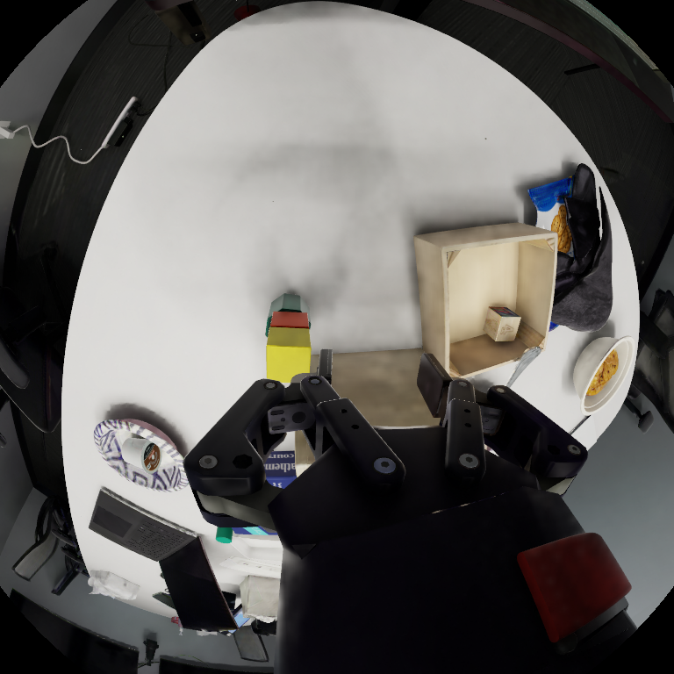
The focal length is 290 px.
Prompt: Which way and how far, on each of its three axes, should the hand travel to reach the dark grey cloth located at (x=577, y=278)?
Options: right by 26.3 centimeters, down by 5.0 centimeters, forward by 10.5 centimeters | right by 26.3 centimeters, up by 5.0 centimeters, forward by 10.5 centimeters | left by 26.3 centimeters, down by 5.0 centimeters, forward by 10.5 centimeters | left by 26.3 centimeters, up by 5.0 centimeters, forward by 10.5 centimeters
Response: right by 26.3 centimeters, up by 5.0 centimeters, forward by 10.5 centimeters

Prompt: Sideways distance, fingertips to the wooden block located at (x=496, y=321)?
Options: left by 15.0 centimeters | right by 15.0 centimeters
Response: right by 15.0 centimeters

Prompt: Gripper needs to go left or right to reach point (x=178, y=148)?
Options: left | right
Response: left

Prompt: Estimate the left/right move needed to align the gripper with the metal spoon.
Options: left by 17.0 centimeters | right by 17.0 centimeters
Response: right by 17.0 centimeters

